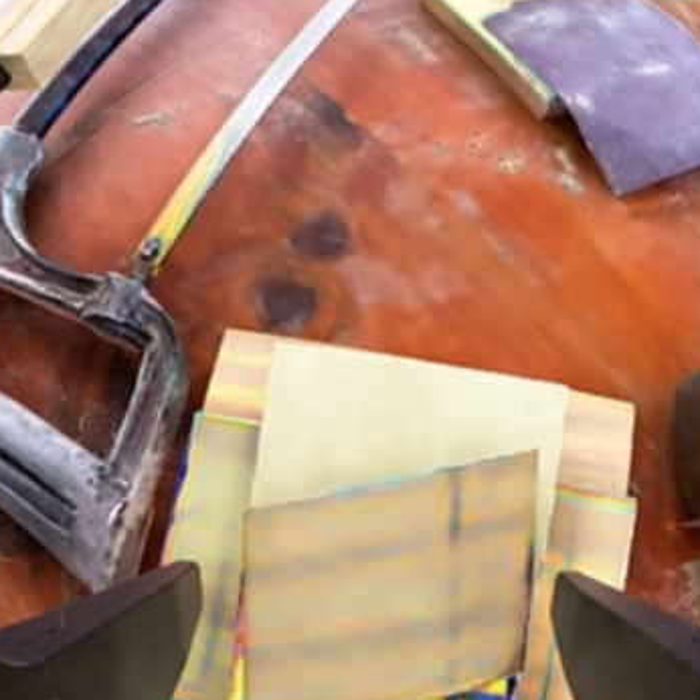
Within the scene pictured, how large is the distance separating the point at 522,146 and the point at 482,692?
194 millimetres

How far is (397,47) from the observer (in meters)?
0.239

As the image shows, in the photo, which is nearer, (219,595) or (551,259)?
(219,595)

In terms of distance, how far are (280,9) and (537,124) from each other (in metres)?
0.139

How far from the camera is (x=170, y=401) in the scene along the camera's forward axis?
6.31 inches

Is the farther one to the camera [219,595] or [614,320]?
[614,320]

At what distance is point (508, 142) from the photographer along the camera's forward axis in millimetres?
215

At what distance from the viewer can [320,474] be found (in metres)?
0.120

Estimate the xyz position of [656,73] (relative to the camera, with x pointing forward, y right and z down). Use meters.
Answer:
(0.211, 0.131, -0.127)

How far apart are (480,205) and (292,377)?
0.112 m

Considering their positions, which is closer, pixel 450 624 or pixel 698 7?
pixel 450 624

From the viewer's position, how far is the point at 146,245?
18.2 cm

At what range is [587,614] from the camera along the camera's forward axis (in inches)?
3.28

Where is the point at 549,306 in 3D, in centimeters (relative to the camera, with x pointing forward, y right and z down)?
(18.7, 6.7, -1.6)

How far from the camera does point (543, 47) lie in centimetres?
21.5

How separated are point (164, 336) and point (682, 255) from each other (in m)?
0.186

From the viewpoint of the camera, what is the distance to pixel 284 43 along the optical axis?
243 mm
